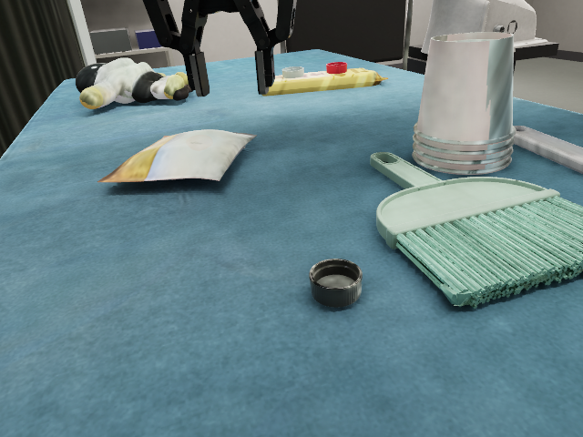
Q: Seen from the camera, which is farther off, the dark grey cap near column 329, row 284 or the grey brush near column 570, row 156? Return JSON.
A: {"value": "grey brush"}
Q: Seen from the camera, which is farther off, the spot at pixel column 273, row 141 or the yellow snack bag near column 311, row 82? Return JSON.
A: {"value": "yellow snack bag near column 311, row 82"}
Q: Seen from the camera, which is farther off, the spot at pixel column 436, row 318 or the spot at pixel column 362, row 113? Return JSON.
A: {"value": "spot at pixel column 362, row 113"}
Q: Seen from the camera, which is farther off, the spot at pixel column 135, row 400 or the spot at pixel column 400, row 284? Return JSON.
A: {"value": "spot at pixel column 400, row 284"}
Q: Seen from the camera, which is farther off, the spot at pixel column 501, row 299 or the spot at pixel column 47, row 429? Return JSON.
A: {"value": "spot at pixel column 501, row 299"}
